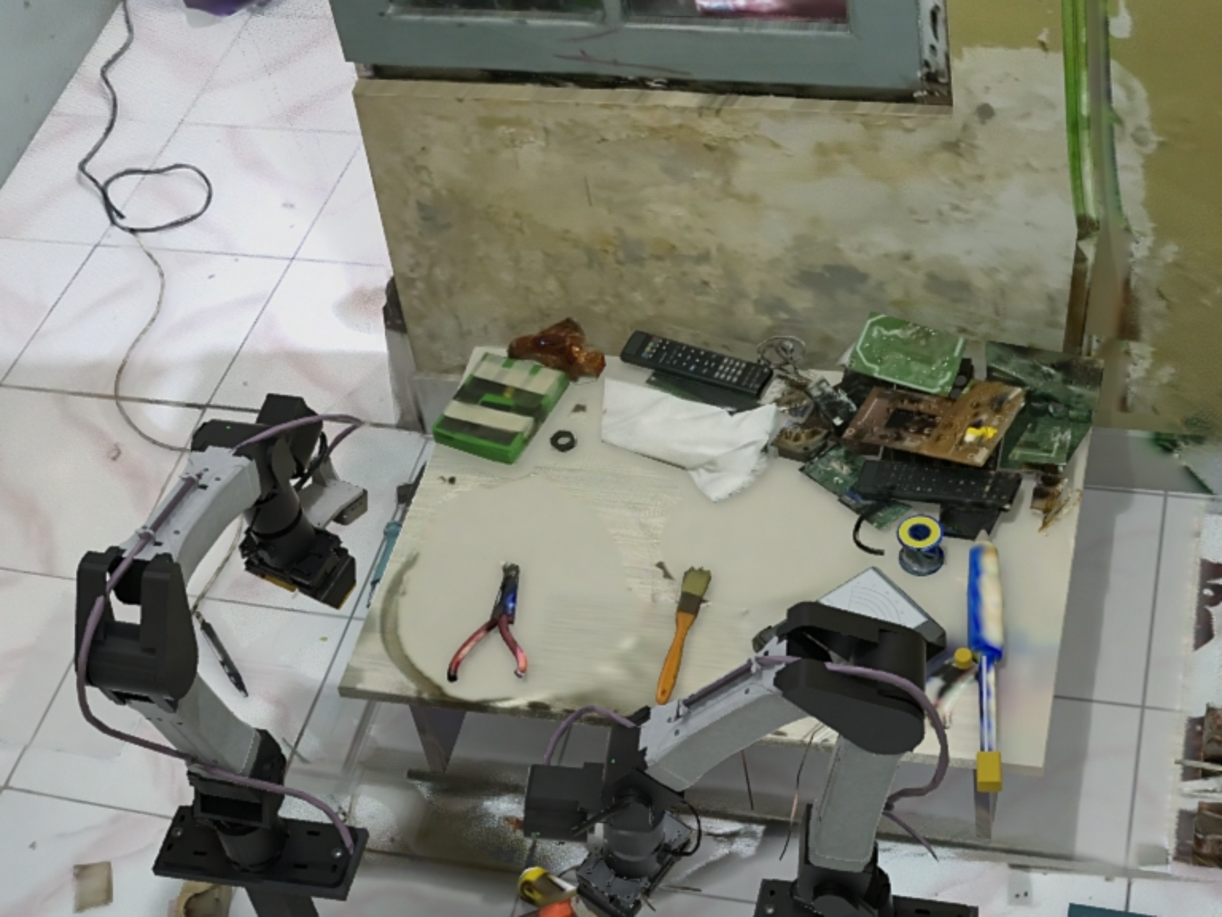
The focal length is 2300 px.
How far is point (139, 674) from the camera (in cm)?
201.8
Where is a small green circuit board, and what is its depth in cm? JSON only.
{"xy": [1039, 441], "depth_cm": 254.3}
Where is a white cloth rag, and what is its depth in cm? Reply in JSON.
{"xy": [719, 446], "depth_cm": 263.0}
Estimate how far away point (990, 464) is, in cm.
254.8
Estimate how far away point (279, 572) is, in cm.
231.8
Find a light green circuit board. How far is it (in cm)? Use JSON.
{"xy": [877, 343], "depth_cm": 262.1}
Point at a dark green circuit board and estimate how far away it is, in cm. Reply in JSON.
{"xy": [1078, 370], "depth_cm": 258.7}
